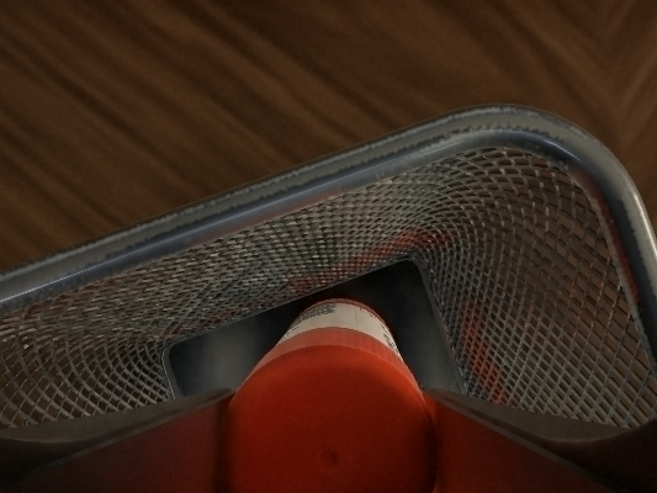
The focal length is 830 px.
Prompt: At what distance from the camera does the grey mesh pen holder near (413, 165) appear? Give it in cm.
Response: roughly 9.8 centimetres

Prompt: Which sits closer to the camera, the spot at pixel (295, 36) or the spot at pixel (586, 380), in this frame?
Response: the spot at pixel (586, 380)

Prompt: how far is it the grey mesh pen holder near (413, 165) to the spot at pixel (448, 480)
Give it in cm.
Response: roughly 3.6 centimetres

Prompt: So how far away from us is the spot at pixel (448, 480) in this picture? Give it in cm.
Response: roughly 9.3 centimetres

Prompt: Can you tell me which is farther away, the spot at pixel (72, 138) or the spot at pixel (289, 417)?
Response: the spot at pixel (72, 138)

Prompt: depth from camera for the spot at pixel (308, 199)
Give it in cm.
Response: roughly 9.7 centimetres

